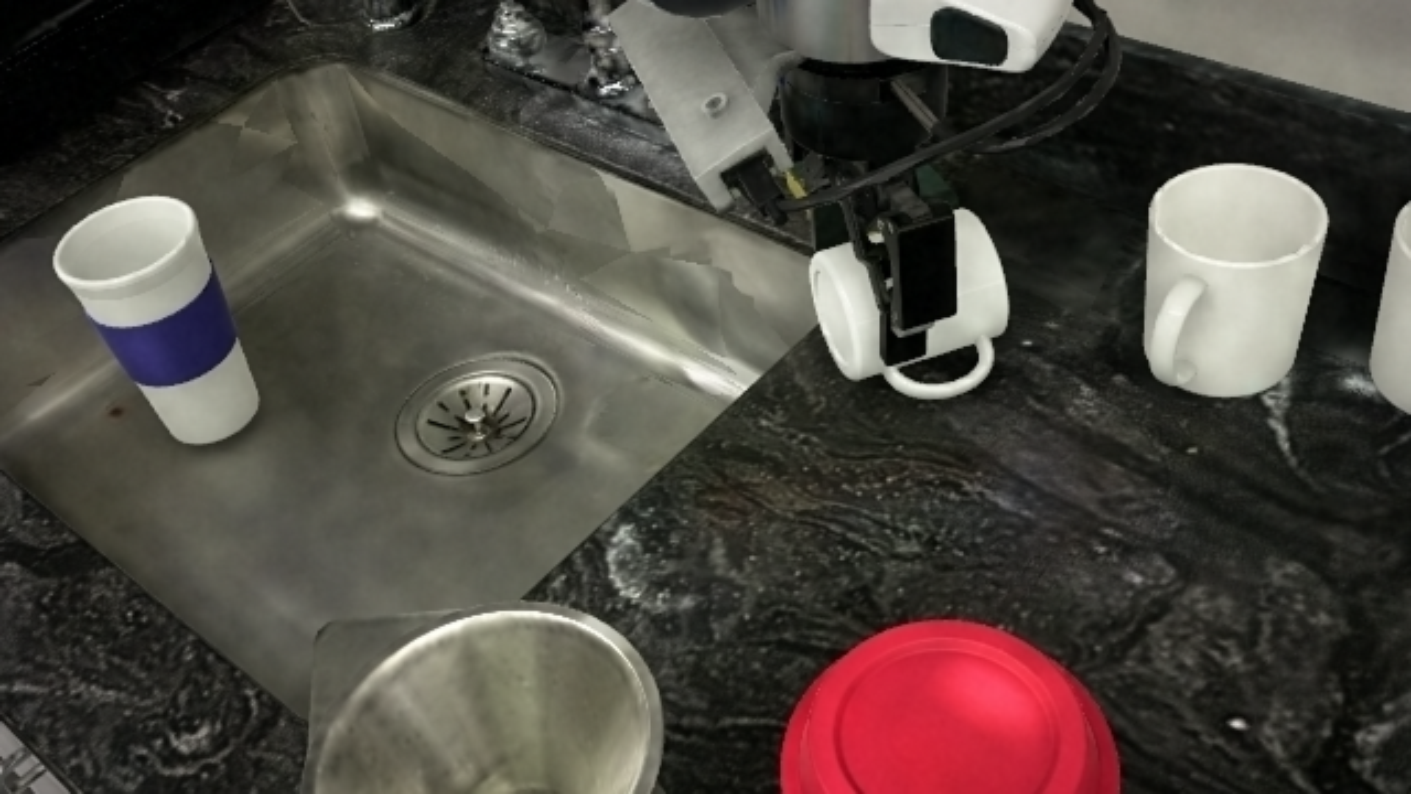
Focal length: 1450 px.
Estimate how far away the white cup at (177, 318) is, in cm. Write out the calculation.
Real span ≈ 17.2 cm
Endpoints: (102, 209), (249, 421)
Span in pixels = sqrt((249 - 102)^2 + (421 - 209)^2) = 258 px
Depth = focal length * real span / span in pixels = 1450 * 17.2 / 258 = 96.7 cm
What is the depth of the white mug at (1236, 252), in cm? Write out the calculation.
Real span ≈ 11.4 cm
Endpoints: (1229, 396), (1241, 163)
Span in pixels = sqrt((1241 - 1229)^2 + (396 - 163)^2) = 233 px
Depth = focal length * real span / span in pixels = 1450 * 11.4 / 233 = 70.9 cm
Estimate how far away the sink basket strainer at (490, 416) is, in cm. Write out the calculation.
Real span ≈ 8.2 cm
Endpoints: (418, 416), (531, 416)
Span in pixels = 531 - 418 = 113 px
Depth = focal length * real span / span in pixels = 1450 * 8.2 / 113 = 105.2 cm
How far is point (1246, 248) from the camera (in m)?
0.737
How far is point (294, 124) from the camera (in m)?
1.122
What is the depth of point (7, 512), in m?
0.783
